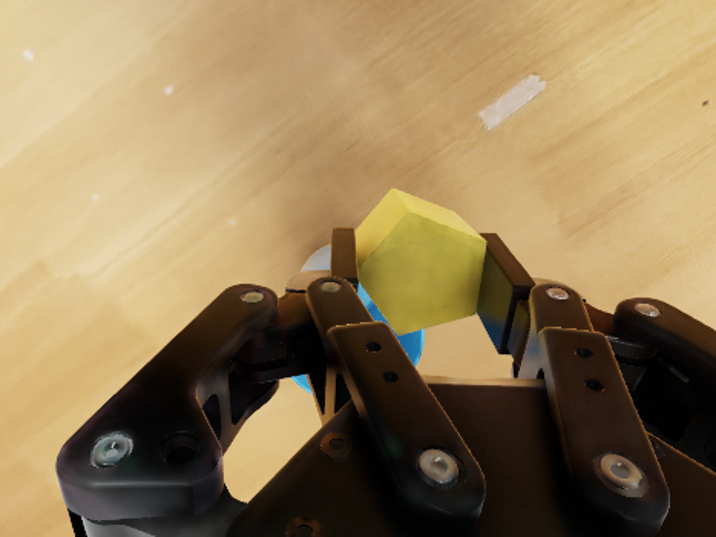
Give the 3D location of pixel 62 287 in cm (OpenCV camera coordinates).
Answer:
(-20.4, 1.3, 32.4)

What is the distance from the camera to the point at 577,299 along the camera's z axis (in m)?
0.122

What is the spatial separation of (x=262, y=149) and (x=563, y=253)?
0.212 m

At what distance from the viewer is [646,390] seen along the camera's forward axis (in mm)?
130

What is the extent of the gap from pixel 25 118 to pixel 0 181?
4.5 centimetres

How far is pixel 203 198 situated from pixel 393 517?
10.87 inches

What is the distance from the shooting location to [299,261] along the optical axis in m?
0.333

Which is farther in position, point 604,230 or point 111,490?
point 604,230

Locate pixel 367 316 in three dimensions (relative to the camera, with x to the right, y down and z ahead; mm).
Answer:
(1, 10, 109)

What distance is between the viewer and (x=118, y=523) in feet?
0.237

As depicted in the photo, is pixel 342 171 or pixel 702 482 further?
pixel 342 171

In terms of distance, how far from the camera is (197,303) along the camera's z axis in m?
0.337

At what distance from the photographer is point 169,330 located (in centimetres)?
34.3

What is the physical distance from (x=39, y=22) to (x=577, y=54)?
31.5cm

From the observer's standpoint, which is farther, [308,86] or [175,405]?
[308,86]

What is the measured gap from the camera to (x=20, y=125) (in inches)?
11.26

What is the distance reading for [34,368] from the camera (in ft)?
1.128
